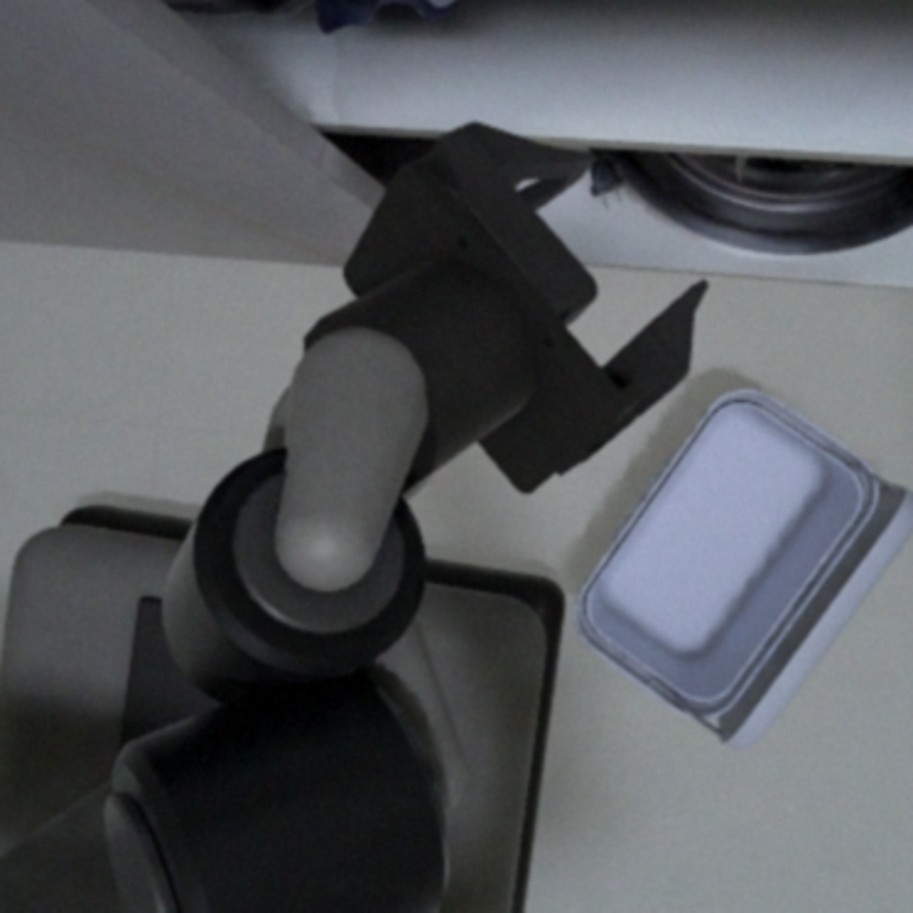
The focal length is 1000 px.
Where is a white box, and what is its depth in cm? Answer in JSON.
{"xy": [774, 509], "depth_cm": 94.5}
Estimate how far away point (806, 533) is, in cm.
90.2
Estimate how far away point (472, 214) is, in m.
0.313
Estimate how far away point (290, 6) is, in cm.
51.4
